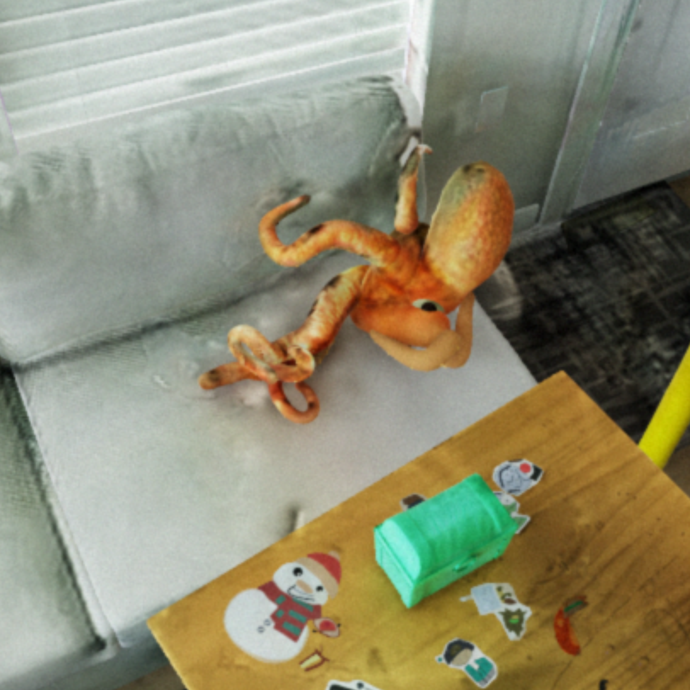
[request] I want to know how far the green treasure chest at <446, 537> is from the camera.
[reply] Estimated at 96 cm.
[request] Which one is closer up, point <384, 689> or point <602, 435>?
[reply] Point <384, 689> is closer to the camera.
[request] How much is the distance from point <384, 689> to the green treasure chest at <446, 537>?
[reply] Straight line: 17 cm.
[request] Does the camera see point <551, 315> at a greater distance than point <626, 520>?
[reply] Yep.
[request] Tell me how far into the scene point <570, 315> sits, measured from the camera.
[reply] The depth is 249 cm.
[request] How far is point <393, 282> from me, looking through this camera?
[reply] Looks like 178 cm.
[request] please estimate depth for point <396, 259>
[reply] Its depth is about 178 cm.
